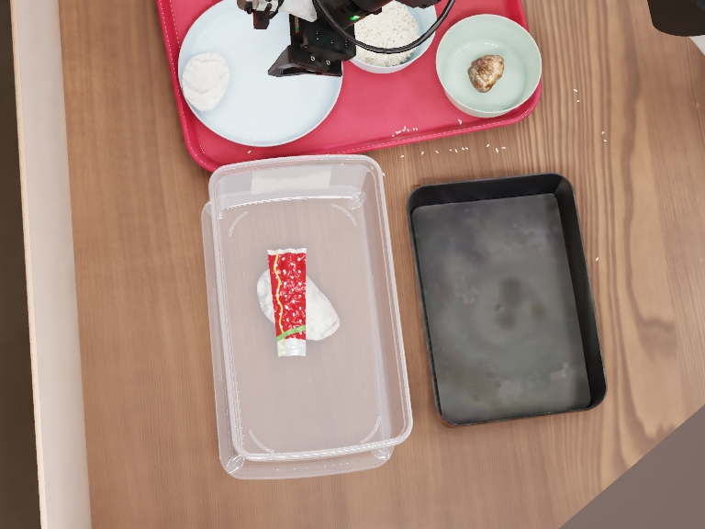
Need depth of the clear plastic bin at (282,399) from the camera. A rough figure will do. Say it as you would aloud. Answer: Two hundred twenty centimetres.
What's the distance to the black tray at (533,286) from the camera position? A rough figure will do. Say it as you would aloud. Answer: Two hundred twenty-six centimetres.
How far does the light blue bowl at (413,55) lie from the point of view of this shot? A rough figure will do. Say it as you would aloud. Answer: Two hundred thirty-two centimetres.
